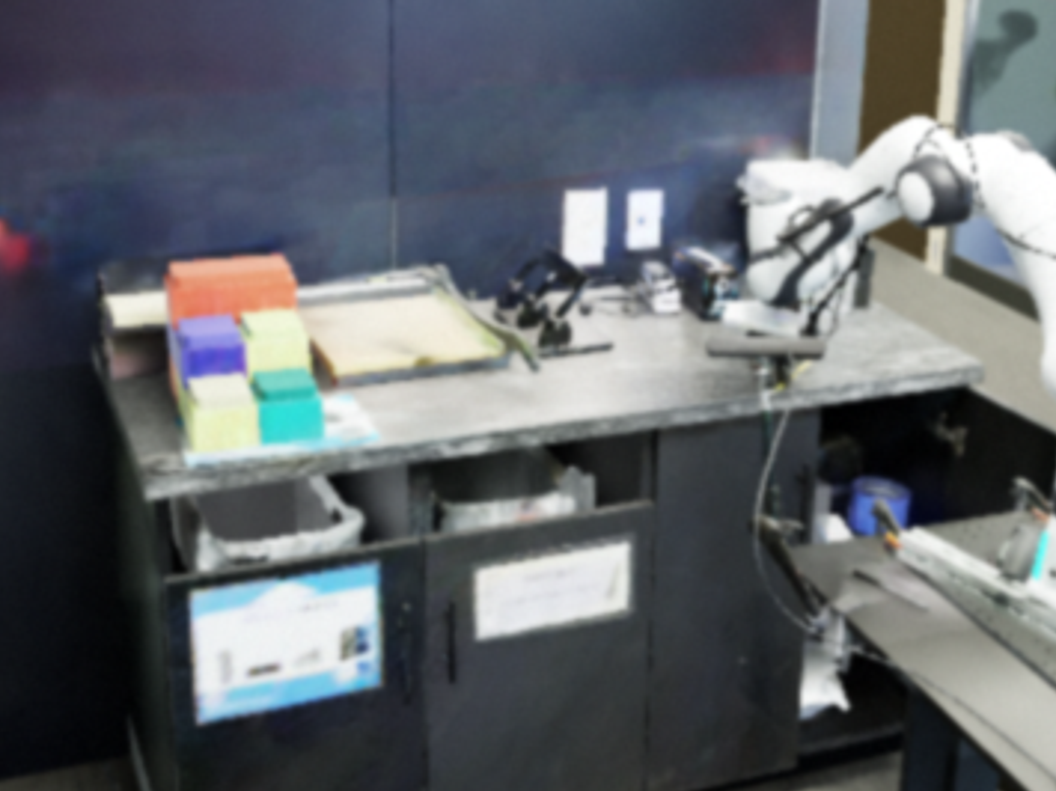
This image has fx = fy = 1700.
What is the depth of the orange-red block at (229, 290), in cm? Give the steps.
True span: about 20.3 cm
Edge pixels: (166, 296), (297, 284)
Apparent span = sqrt((297 - 166)^2 + (296 - 284)^2) = 132 px
Depth = focal length * true span / apparent span = 1700 * 20.3 / 132 = 261.4 cm
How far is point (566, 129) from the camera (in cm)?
326.8
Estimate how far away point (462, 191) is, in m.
3.221
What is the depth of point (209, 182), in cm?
302.1
